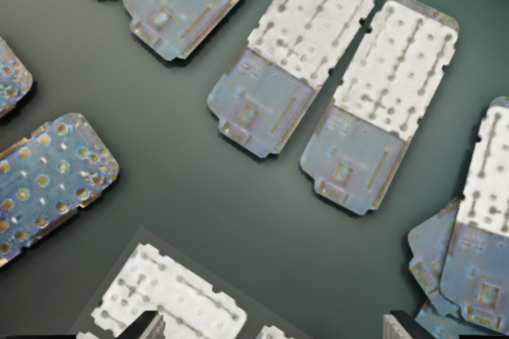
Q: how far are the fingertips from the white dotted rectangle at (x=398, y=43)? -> approximately 0.165 m
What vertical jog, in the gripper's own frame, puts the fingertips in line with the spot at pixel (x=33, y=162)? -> up 0.064 m
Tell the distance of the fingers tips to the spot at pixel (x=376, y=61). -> approximately 0.151 m
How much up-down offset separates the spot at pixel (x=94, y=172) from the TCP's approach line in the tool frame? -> up 0.059 m
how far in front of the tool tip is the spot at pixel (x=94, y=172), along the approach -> approximately 0.056 m
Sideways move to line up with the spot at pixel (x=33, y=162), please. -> left 0.125 m
